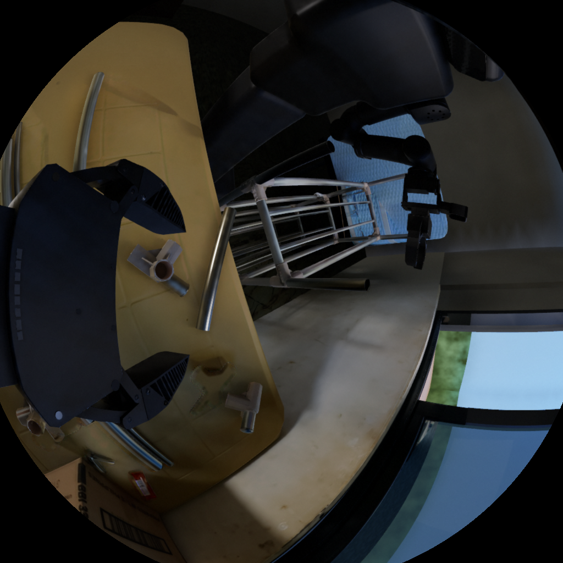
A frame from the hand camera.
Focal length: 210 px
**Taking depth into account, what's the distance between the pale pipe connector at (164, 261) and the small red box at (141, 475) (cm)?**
about 36.4 centimetres

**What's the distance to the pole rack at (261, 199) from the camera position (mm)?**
about 416 millimetres

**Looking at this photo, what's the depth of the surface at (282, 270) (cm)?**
about 44.9 centimetres

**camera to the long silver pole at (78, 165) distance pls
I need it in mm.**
about 154 millimetres

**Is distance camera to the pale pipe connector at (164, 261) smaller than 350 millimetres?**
yes

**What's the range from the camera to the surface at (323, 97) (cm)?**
about 33.7 centimetres

